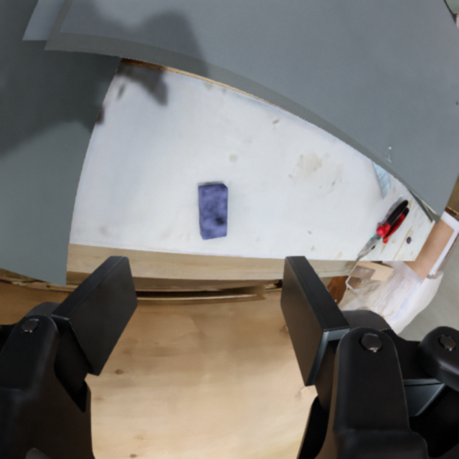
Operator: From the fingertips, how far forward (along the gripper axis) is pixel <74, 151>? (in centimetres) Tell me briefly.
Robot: 9.6 cm ahead.
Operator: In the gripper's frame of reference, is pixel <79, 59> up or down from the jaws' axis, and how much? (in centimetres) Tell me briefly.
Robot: 13.8 cm up in the wrist view.
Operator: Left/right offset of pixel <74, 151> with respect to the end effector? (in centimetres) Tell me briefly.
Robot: Estimate: 12.5 cm to the left.
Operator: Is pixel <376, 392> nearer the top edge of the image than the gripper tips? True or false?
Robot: False.
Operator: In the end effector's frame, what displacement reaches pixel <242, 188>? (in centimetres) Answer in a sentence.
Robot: 2.3 cm to the right, 1.0 cm up and 19.1 cm forward to get there.
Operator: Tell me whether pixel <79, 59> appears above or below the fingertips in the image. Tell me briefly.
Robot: In the image, pixel <79, 59> is above the fingertips.
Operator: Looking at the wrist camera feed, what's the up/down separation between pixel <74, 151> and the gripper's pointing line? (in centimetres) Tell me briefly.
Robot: Should be 5.9 cm up.
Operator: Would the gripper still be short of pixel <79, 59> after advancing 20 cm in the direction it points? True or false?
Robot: false
